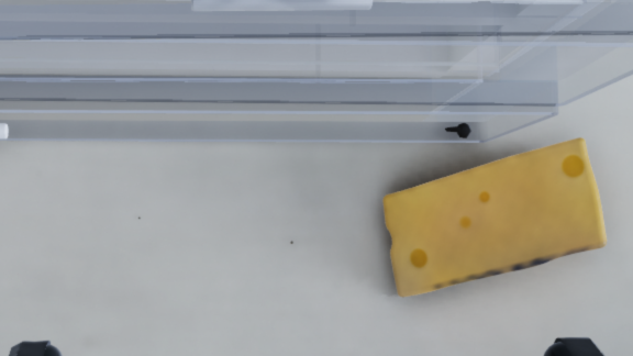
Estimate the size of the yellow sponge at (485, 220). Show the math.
True span ~ 7.0 cm
Edge pixels: (391, 247), (598, 190)
Apparent span = sqrt((598 - 391)**2 + (247 - 190)**2) = 215 px
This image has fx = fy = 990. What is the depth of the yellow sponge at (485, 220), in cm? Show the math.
Depth = focal length * true span / apparent span = 990 * 7.0 / 215 = 32.2 cm
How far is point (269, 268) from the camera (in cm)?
33.5
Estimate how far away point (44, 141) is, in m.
0.339
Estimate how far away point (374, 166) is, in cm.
33.8
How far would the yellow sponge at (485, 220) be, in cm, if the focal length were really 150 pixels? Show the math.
Depth = focal length * true span / apparent span = 150 * 7.0 / 215 = 4.9 cm
